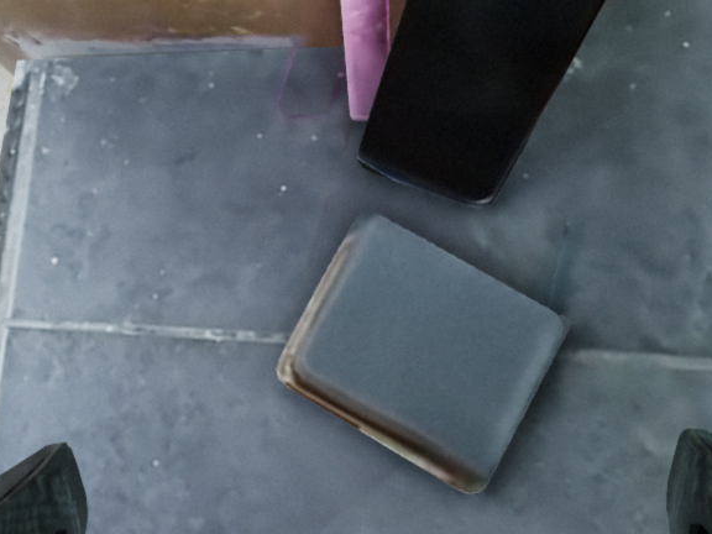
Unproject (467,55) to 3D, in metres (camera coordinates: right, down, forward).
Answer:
(0.045, -0.085, 0.280)

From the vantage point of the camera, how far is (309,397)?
304 mm

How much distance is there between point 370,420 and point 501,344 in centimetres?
6.6

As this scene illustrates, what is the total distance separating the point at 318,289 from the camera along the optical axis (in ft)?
1.03

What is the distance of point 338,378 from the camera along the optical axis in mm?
305

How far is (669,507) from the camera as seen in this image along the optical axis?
102mm

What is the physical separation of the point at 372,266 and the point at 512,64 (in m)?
0.10

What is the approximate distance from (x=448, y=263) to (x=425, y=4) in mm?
111

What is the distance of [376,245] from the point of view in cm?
31.9

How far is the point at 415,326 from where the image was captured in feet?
1.02

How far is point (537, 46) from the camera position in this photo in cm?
27.0

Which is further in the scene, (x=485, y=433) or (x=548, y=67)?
(x=485, y=433)

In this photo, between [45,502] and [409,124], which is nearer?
[45,502]

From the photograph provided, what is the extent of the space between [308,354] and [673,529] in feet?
0.72

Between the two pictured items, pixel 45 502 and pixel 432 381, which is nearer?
pixel 45 502

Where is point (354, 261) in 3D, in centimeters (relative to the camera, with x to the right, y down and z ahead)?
(-0.1, -0.2, 31.7)

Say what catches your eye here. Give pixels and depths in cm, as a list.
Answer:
- grey rounded rectangular block [453, 398]: 30.2 cm
- black phone [497, 53]: 27.7 cm

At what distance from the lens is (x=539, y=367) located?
0.30 m
